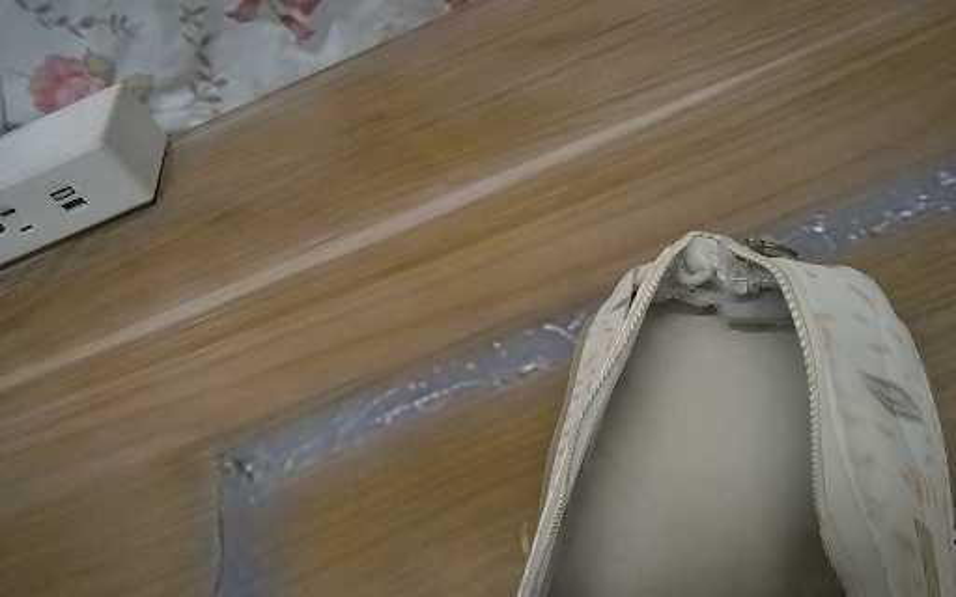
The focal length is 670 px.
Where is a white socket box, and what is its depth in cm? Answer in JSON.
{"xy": [109, 181], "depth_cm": 37.9}
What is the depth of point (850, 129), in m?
0.263
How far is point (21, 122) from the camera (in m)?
0.420
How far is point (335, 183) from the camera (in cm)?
35.2
